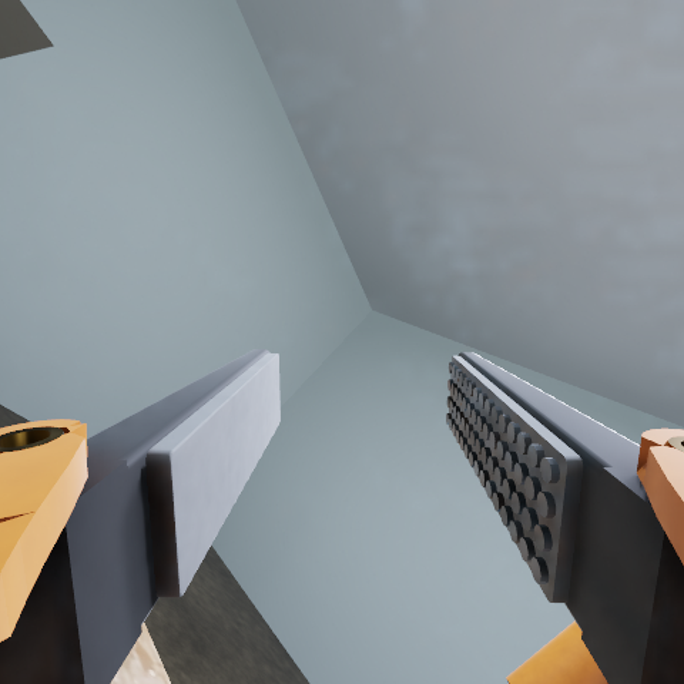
Query: How far must I translate sideways so my jaws align with the spot at x=545, y=673?
A. 11.8 cm right B. 11.8 cm left
Result: A.
Query: how far in front of the tool tip is the spot at x=545, y=673, along the approach
A. 17.6 cm B. 10.8 cm
Result: B.
Query: Up or down, and how much, to bring the fingers in line with the spot at x=545, y=673 in the wrist camera picture?
A. 22.2 cm down B. 22.2 cm up
Result: A.
